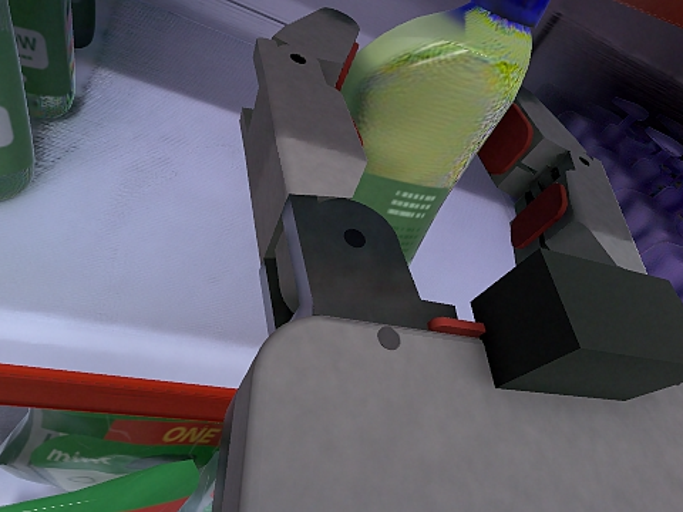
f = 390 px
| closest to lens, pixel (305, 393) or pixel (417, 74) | pixel (305, 393) |
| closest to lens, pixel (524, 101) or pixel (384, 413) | pixel (384, 413) |
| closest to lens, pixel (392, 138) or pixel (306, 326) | pixel (306, 326) |
